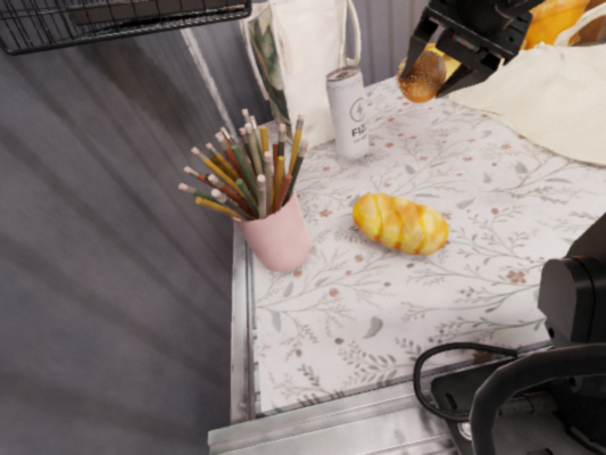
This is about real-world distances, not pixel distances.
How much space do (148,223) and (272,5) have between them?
389 millimetres

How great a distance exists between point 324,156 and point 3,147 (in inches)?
18.22

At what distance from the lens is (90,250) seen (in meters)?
0.18

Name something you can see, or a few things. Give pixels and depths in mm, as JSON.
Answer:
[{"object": "black wire basket", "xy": [242, 14], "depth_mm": 154}, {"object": "white drink can", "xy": [348, 106], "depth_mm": 421}, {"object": "pink cup", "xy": [281, 247], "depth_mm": 314}, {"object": "striped bread roll", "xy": [406, 217], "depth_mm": 297}]

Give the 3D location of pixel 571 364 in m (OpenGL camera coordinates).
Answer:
(0.096, -0.049, -0.099)

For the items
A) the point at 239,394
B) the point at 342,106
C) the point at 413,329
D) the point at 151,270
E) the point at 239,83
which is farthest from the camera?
the point at 239,83

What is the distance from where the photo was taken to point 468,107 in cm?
52.7

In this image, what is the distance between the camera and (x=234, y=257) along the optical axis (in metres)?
0.46

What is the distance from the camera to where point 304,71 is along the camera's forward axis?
48.5 centimetres

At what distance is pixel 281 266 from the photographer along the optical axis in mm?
339

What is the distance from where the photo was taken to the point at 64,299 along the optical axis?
0.15 metres

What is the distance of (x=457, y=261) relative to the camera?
30.4 cm

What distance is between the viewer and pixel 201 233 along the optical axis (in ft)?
1.21

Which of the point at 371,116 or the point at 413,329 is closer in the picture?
the point at 413,329

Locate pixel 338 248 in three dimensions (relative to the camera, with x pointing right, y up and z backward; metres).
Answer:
(0.046, -0.029, -0.357)

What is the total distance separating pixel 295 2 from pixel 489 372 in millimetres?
547

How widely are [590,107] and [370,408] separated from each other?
51.1cm

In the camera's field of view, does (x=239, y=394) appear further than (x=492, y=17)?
Yes
